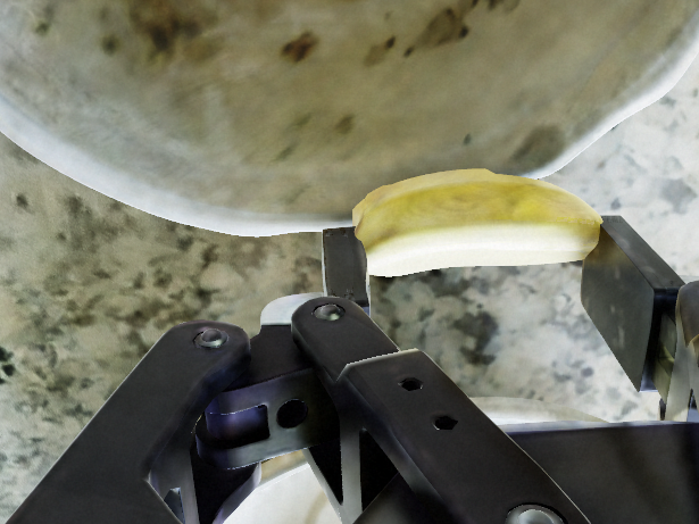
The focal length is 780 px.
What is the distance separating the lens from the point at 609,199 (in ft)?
0.828

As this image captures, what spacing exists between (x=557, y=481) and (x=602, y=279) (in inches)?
3.08

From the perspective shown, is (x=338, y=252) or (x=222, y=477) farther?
(x=338, y=252)

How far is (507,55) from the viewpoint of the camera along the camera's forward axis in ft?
0.655

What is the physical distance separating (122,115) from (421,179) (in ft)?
0.238

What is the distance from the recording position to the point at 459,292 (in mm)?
264

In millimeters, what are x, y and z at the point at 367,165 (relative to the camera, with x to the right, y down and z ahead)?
(4, -24, 193)

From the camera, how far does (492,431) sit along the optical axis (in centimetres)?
8.9

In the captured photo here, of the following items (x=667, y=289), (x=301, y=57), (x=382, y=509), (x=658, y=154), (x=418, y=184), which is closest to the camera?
(x=382, y=509)

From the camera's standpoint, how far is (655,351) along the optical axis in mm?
140

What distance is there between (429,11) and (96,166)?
0.332ft

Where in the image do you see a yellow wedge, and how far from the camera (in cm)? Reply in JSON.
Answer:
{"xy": [514, 213], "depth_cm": 15.6}

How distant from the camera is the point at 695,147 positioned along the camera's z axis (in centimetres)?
24.6

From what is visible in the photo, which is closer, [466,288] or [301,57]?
[301,57]

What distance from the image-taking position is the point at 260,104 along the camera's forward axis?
0.204 metres

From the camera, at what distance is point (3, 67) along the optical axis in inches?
6.78

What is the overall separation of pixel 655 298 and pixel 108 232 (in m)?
0.172

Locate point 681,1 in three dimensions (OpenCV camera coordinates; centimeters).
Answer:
(7.3, -5.7, 17.2)
